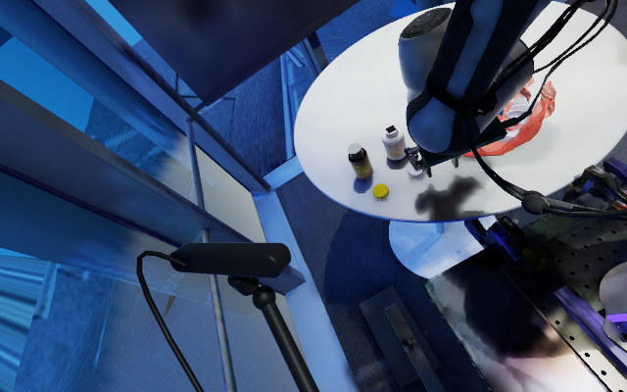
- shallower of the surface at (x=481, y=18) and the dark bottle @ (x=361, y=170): the surface at (x=481, y=18)
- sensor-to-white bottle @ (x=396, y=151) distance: 72.8 centimeters
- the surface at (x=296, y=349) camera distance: 36.3 centimeters
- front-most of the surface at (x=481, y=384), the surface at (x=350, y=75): the surface at (x=350, y=75)
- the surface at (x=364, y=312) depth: 160.6 centimeters
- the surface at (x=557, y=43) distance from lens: 75.0 centimeters
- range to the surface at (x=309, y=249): 196.4 centimeters
